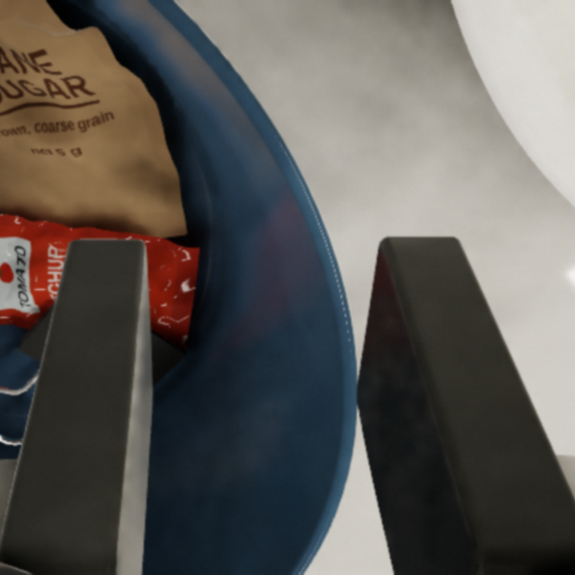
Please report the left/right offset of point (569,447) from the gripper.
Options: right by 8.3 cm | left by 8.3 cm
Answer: right by 8.3 cm
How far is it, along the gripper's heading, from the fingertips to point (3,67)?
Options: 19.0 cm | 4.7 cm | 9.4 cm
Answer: 9.4 cm
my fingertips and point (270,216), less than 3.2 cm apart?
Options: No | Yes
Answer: No
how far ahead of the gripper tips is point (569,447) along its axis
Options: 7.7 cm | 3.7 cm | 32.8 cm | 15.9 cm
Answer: 7.7 cm
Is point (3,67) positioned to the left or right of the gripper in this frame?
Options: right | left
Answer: left
